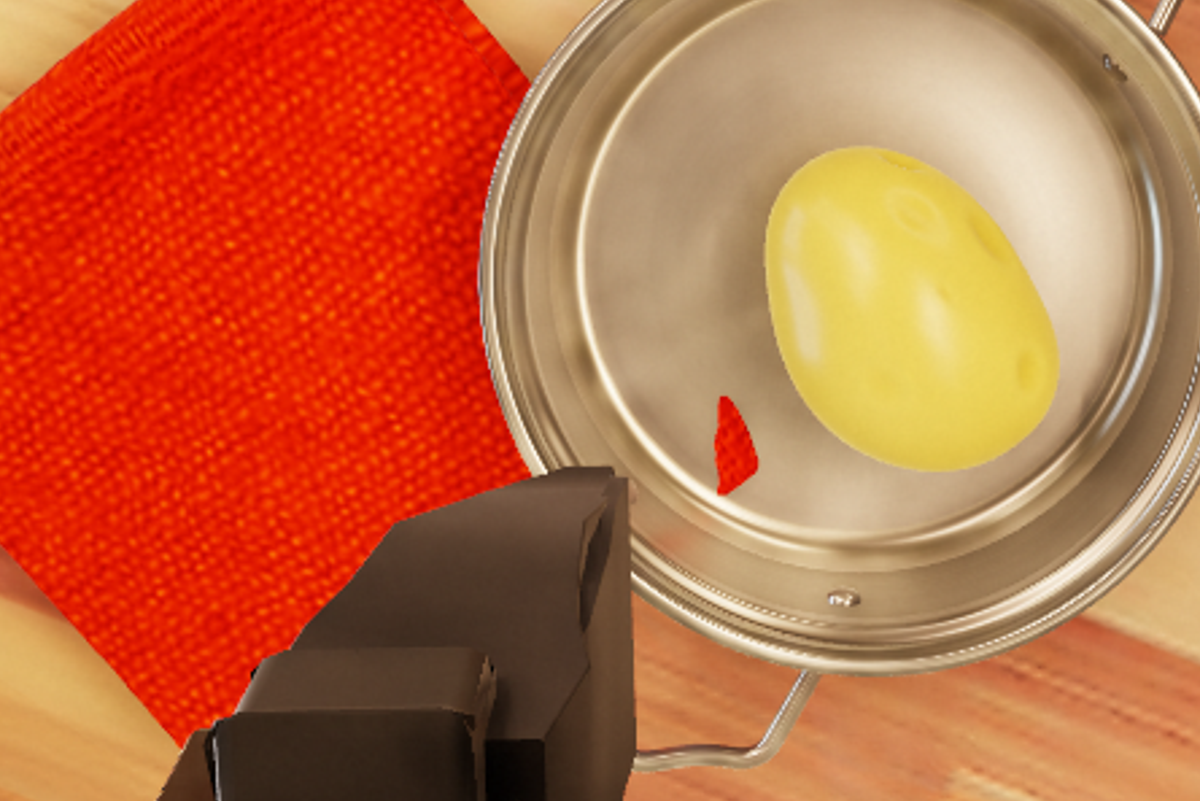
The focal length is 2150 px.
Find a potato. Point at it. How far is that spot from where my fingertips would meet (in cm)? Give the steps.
Where the fingertips would meet: at (916, 608), depth ≈ 15.8 cm
Potato: at (923, 324), depth ≈ 26.5 cm
Ahead = object depth − fingertip depth = 26.5 − 15.8 = 10.7 cm
Right of the fingertips ≈ 0.5 cm
Down from the fingertips ≈ -1.7 cm
Distance = √(ahead² + right² + down²) = √(10.7² + 0.5² + (-1.7)²) = 10.8 cm
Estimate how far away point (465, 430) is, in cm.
30.3
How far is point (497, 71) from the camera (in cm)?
29.6
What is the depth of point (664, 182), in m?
0.29
